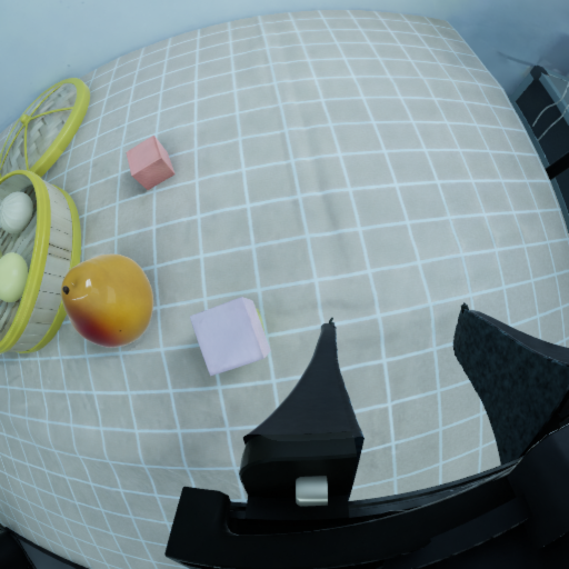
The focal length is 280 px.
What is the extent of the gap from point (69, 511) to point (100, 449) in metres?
0.162

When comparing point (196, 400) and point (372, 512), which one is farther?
point (196, 400)

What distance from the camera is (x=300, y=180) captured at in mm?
248

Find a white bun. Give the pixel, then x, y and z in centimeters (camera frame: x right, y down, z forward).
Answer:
(15, 221), at (-31.0, -7.2, 21.4)

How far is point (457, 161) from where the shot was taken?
24.5cm

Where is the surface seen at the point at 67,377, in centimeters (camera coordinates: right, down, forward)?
(-24.0, 10.3, 23.6)

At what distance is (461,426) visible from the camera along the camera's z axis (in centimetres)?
20.7

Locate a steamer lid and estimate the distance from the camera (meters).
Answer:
[42,119], 0.259 meters

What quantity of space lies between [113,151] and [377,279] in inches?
12.75

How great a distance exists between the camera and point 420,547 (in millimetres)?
26

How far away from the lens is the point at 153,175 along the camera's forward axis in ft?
0.790

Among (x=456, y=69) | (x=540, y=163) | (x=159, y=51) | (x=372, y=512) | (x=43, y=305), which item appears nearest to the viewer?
(x=372, y=512)

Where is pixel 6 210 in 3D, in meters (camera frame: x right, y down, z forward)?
(-0.319, -0.085, 0.203)

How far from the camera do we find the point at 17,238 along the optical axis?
238 millimetres

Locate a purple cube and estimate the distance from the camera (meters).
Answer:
[227,345], 0.161 meters

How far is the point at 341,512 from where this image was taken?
0.151 ft

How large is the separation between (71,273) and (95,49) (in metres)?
0.421

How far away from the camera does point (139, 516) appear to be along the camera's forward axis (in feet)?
0.689

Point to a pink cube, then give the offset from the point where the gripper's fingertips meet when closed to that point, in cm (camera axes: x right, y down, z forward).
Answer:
(155, 160), offset (-17.0, -13.5, 10.9)

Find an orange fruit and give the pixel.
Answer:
[115, 285]

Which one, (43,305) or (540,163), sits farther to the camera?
(540,163)

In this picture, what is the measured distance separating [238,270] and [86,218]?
0.197 m
